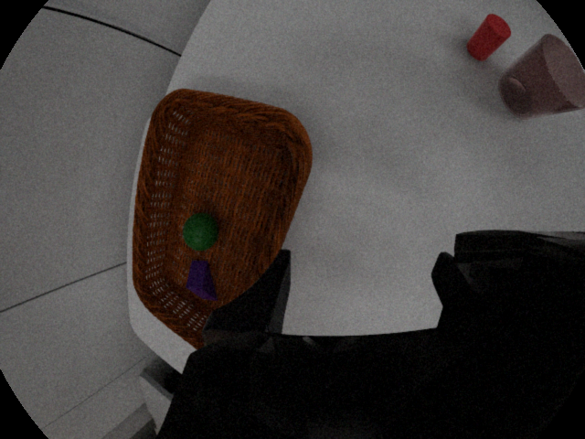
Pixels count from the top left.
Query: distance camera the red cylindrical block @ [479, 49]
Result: 12.4 centimeters.
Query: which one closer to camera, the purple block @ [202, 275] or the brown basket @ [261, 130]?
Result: The brown basket.
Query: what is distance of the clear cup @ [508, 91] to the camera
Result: 12.1 centimeters.
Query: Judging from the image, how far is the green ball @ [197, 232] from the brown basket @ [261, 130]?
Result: 12.2 centimeters.
